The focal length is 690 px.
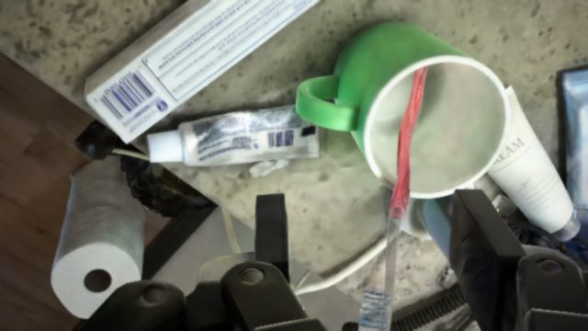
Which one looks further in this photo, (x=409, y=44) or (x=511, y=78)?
(x=511, y=78)

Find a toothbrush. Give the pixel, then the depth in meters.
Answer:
(382, 310), 0.290 meters

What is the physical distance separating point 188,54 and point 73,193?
2.985 feet

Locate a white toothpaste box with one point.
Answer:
(166, 75)

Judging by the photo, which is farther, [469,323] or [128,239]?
[128,239]

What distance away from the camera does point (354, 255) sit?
0.466 meters

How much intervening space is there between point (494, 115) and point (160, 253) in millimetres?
1090

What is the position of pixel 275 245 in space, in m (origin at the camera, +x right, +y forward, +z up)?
(-0.004, 0.147, -0.017)

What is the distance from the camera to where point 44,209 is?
133.0 cm

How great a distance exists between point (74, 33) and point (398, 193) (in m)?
0.193

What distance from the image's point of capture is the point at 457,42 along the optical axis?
413mm

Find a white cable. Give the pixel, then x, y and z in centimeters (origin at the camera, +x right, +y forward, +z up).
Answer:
(383, 243), at (6.0, 45.9, -5.2)

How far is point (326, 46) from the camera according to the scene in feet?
1.310

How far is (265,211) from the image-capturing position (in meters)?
0.162

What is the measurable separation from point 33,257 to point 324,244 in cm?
106.9

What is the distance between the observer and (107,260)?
1.016 m

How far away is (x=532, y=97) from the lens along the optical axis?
43.9 cm

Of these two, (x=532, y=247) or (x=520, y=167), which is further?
(x=520, y=167)

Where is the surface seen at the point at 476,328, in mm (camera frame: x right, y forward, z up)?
(137, 515, -123)

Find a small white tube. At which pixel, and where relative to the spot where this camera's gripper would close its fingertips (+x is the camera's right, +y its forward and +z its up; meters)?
[278,127], offset (-0.028, 0.226, 0.037)

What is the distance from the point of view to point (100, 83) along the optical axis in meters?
0.356
